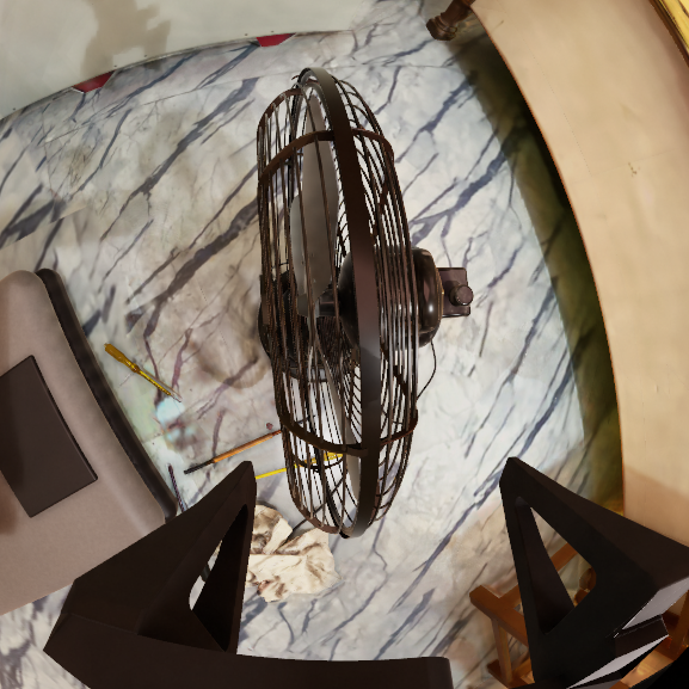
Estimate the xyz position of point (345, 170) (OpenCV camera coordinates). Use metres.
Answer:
(0.001, -0.082, 0.167)

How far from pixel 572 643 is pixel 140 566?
10.8 cm

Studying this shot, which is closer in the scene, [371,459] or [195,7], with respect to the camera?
[371,459]

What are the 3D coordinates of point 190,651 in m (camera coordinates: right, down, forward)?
(-0.024, 0.047, 0.042)

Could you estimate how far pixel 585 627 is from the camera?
6.2 centimetres

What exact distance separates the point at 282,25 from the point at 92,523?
1001 mm

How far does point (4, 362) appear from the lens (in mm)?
385

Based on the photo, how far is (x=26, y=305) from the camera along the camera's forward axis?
40.3cm

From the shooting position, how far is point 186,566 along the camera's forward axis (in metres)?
0.065

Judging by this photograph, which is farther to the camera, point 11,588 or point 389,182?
point 11,588

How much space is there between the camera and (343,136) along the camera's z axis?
0.565 ft

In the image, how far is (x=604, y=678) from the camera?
0.192 ft

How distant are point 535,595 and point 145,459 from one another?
2.015 ft

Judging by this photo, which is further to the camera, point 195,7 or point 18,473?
point 195,7

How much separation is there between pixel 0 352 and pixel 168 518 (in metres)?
0.380

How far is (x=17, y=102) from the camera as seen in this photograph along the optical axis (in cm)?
44.5

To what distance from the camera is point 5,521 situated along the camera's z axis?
37.2 centimetres
